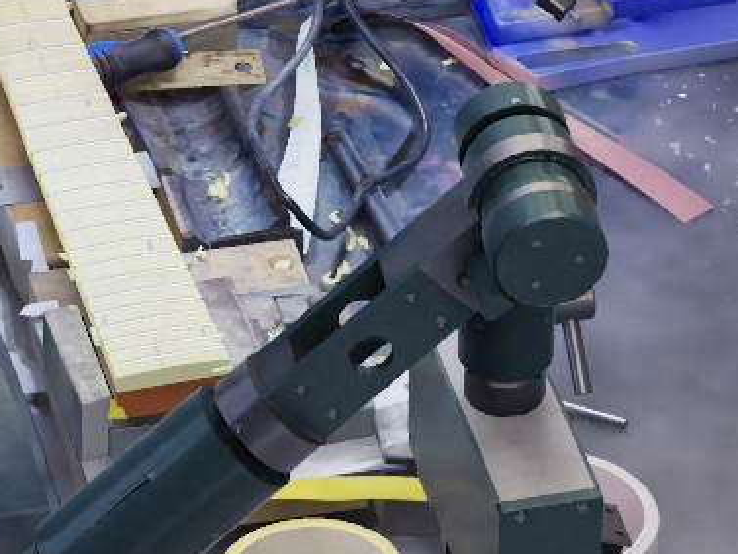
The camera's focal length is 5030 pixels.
viewer distance to the spot at (132, 363): 239 cm
the spot at (431, 298) → the spot at (423, 257) length: 2 cm
the spot at (431, 298) z distance from camera: 199 cm
